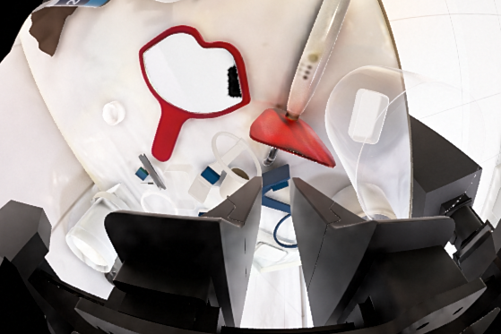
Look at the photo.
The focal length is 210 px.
To line the gripper up with the red hand mirror located at <202, 72>, it should move 6.8 centimeters to the left and 6.4 centimeters up.
The up/down move of the end effector in its own frame that lines it up with the curing light located at <327, 25> is 10.5 centimeters up.
From the hand camera's perspective, the surface at <293, 115> is offset from the gripper centerline by 2.3 centimeters up.
Right now, the surface at <159, 42> is 18.9 centimeters from the gripper tips.
The left/right gap between the gripper fingers and the curing light located at <327, 25> measures 4.5 centimeters to the right.
In the gripper's forward direction, the gap from the tips to the curing light located at <327, 25> measures 8.2 centimeters.
